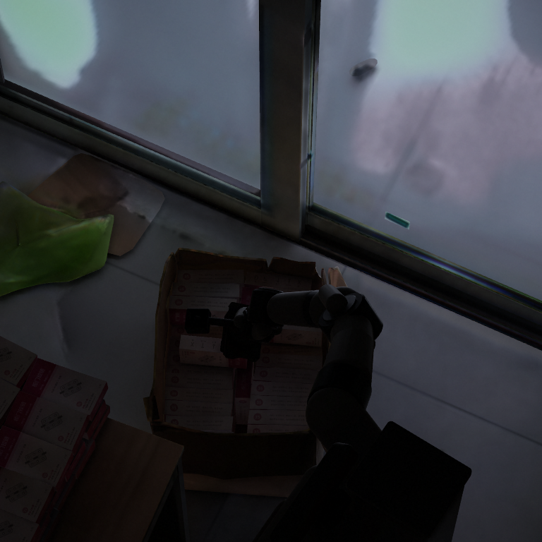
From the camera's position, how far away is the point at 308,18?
3.588 m

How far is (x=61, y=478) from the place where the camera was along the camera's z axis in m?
3.447

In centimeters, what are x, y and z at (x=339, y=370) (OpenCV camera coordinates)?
(10.2, 15.0, 320.9)

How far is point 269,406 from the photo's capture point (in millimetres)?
3911

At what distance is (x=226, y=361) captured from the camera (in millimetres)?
3917

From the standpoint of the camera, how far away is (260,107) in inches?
153.83

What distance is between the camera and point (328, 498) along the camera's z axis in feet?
9.925

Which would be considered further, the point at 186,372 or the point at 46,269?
the point at 46,269

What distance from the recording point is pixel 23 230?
167.25 inches

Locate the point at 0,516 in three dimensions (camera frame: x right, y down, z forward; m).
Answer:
(-0.431, 0.391, 3.405)

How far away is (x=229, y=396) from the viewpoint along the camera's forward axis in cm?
392.1

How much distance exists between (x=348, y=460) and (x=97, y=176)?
4.788 feet

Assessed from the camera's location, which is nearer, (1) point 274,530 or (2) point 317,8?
(1) point 274,530

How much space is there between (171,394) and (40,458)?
0.515m

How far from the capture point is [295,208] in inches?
164.49

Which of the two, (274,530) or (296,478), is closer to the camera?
(274,530)

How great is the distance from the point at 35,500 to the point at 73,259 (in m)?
0.911

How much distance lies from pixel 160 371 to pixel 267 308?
1.085 ft

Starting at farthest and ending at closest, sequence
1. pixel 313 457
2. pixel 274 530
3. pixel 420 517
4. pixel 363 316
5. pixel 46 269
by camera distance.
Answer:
pixel 46 269 > pixel 313 457 > pixel 363 316 > pixel 274 530 > pixel 420 517

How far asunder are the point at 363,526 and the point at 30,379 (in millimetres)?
857

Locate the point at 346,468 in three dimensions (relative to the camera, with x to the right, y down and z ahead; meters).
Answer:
(0.107, 0.282, 3.042)

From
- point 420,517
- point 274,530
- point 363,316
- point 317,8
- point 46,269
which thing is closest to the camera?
point 420,517

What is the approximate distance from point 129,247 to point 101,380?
803mm
